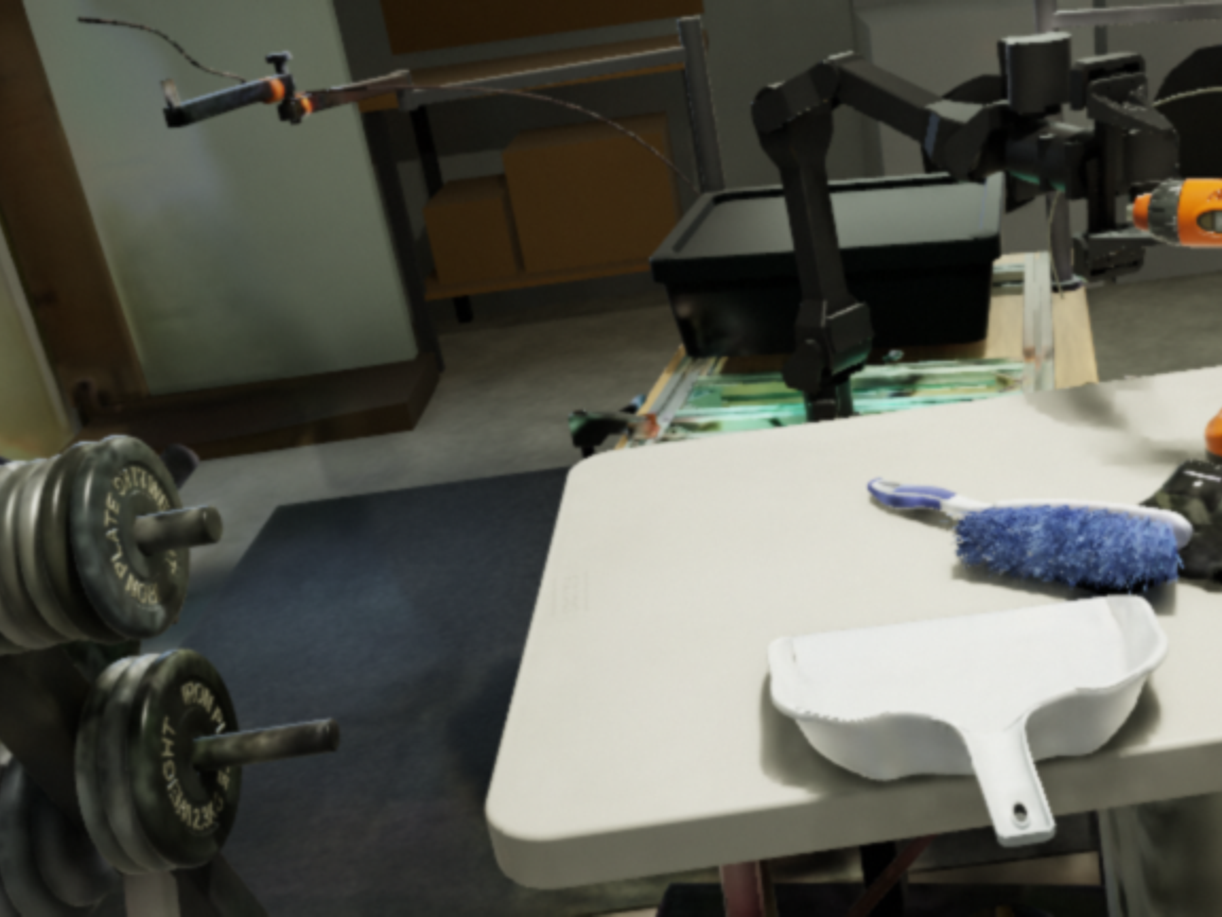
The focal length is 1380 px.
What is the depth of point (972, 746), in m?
0.758
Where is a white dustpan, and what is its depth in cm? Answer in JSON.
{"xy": [974, 714], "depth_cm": 87.3}
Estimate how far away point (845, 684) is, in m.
0.922
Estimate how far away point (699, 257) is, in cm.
183.4
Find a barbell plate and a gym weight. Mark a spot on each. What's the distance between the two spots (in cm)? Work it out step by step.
Barbell plate: pixel (117, 811), depth: about 97.9 cm
Gym weight: pixel (185, 835), depth: about 101.7 cm
Offset in the image plane: about 4.1 cm
Depth offset = 101.7 - 97.9 = 3.8 cm
Total distance = sqrt(offset in the image plane^2 + depth offset^2) = sqrt(4.1^2 + 3.8^2) = 5.6 cm
